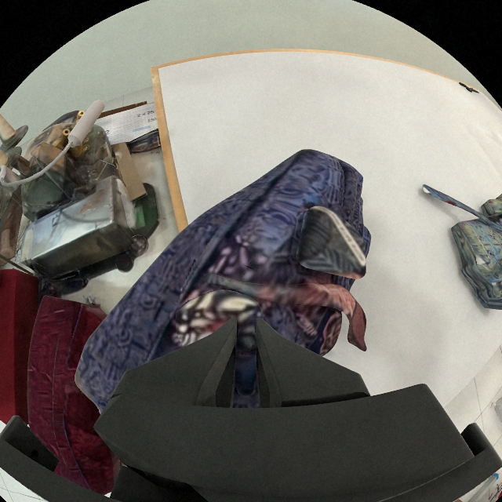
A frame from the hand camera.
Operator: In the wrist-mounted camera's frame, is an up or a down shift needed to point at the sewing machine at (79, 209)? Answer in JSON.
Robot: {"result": "up"}
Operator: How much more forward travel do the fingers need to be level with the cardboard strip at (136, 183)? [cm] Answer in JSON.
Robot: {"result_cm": 34.7}
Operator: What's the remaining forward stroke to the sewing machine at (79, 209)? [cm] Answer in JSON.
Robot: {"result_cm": 22.0}
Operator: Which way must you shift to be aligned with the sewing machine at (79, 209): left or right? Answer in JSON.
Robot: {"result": "left"}
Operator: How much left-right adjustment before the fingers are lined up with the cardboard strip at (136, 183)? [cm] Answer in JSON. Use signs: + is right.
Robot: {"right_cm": -22.5}
